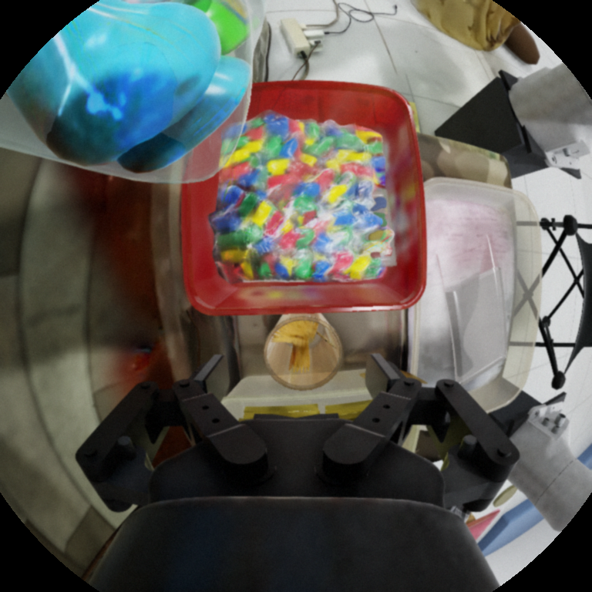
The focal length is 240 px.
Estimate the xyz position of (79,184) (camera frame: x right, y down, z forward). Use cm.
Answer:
(-10.3, -5.3, 7.5)

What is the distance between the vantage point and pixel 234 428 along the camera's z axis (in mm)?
61

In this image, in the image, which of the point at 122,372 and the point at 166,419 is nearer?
the point at 166,419

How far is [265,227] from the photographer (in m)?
0.211

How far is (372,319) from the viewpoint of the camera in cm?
25.1

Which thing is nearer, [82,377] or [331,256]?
[82,377]

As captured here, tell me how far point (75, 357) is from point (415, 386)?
0.607 ft

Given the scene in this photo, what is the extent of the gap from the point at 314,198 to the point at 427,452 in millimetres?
380

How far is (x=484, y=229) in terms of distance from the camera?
218mm

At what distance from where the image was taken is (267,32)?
15.69 inches

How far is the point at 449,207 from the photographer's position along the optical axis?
217mm

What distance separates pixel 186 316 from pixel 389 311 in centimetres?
20.0

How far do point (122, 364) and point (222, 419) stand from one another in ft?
0.398

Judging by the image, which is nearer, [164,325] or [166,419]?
[166,419]

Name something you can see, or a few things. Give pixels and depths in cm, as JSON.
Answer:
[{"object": "translucent plastic sleeve", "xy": [479, 304], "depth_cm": 21.9}, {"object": "translucent rectangular tub", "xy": [526, 265], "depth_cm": 21.3}, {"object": "folding stool", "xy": [548, 343], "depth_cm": 32.2}, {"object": "multicoloured packet", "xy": [252, 169], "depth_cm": 20.1}]

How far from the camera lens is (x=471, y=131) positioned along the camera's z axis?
1.050 feet

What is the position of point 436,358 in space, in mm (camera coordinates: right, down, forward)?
(162, 71, 243)

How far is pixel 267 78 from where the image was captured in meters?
0.430
